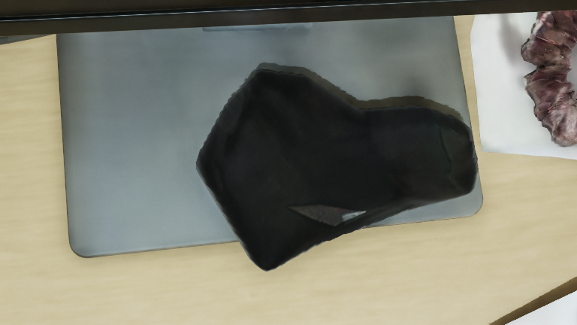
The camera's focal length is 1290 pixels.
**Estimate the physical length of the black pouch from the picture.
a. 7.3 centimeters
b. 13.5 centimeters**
b

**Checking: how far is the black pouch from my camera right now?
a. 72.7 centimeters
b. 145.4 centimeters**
a

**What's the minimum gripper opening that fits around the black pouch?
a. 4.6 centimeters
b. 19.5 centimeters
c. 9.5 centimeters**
c

